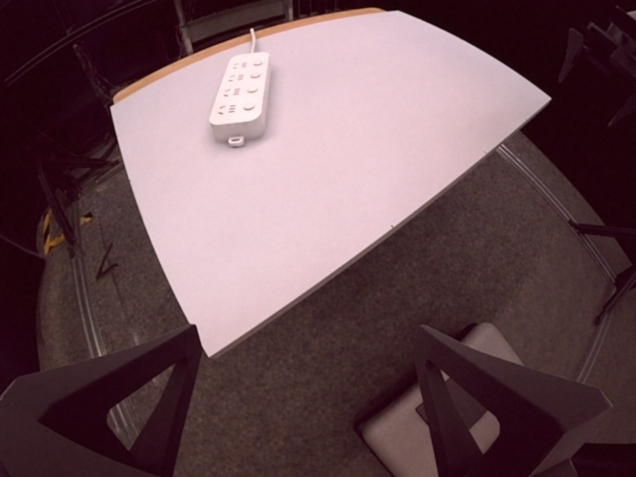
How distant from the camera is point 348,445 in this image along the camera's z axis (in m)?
0.681

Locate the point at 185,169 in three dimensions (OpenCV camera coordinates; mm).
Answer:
(-163, -85, 320)

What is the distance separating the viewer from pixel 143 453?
6.5 cm

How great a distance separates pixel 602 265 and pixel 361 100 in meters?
1.496

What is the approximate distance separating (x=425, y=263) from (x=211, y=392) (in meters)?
0.831

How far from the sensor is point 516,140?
51.73 inches

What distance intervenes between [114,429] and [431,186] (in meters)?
1.150

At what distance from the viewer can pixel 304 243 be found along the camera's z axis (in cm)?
27.2

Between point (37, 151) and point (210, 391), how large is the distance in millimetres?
1238

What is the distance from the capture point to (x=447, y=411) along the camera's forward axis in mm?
80

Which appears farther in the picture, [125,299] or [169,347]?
[125,299]

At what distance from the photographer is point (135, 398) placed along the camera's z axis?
0.716m

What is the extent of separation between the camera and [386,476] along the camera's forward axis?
627mm

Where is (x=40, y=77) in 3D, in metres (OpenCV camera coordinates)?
(-1.333, -0.772, 0.743)

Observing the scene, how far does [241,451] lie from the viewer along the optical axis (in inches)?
26.13

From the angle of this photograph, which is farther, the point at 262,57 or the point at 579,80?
the point at 579,80
